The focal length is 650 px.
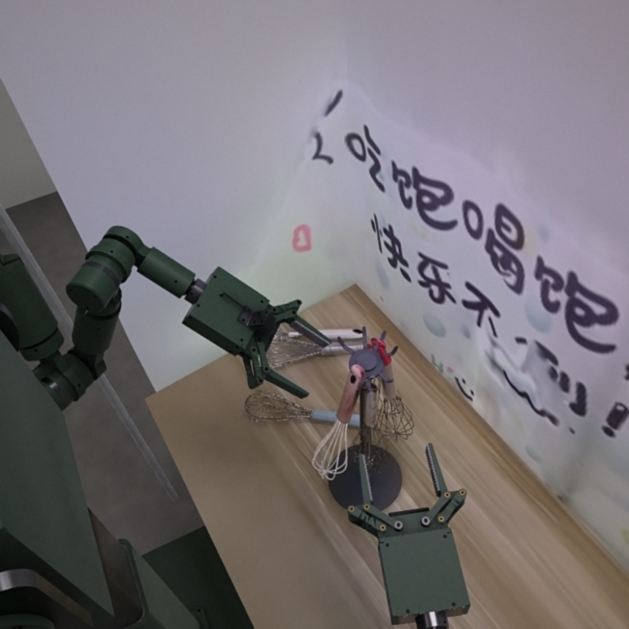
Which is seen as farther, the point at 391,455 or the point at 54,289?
the point at 54,289

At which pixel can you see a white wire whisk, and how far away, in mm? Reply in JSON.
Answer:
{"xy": [353, 379], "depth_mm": 915}

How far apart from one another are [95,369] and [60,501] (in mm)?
418

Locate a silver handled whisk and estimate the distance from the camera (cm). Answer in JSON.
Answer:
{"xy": [326, 350], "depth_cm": 141.5}

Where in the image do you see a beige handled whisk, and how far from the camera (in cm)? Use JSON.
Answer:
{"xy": [389, 373], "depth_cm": 96.2}

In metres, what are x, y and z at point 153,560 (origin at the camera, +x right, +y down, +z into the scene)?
(-0.393, 0.600, 1.597)

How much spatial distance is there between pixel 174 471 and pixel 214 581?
588 mm

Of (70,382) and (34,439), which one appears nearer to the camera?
(34,439)

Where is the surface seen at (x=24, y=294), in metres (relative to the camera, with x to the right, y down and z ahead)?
(-0.431, -0.030, 0.971)

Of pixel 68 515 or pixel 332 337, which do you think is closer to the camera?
pixel 68 515

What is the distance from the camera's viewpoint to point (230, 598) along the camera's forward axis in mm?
1530

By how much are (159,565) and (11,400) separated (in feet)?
3.431

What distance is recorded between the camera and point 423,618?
758mm

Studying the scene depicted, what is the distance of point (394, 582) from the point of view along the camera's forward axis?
0.780 metres

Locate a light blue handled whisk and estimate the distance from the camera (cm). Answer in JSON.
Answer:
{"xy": [319, 414], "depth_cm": 131.6}

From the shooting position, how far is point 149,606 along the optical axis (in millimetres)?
1022

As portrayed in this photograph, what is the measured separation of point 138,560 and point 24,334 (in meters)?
0.418

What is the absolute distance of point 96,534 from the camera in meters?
0.912

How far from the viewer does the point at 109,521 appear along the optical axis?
200.4 cm

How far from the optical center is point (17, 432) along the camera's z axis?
659 mm

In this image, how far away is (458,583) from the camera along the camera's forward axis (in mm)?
774
